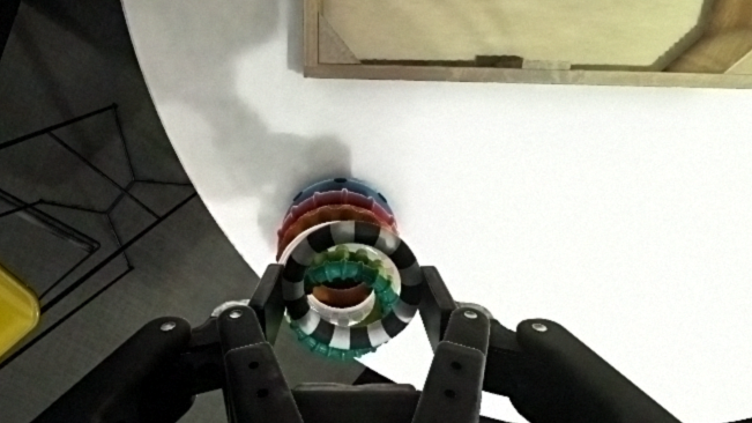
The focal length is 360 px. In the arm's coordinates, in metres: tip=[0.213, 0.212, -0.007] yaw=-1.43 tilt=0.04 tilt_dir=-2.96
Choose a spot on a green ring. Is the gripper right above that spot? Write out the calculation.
Green ring: pixel (315, 276)
Going straight down, the gripper lands at: (351, 227)
Offset right in the image ≈ -0.019 m
Offset up in the image ≈ -0.017 m
Image right, in the arm's axes = (cos(yaw), sin(yaw)) = (cos(-1.43), sin(-1.43)) = (0.140, -0.990)
Image up, in the arm's axes = (-sin(yaw), cos(yaw)) = (0.990, 0.140)
Move = offset right * image right + offset up * image up = -0.019 * (0.140, -0.990) + (-0.017) * (0.990, 0.140) = (-0.019, 0.016) m
Target = tip + move = (0.213, 0.212) + (-0.019, 0.016) = (0.194, 0.228) m
Distance to move = sqrt((-0.019)^2 + 0.016^2) = 0.025 m
Lined up (within 0.02 m)? 0.025 >= 0.02, so no
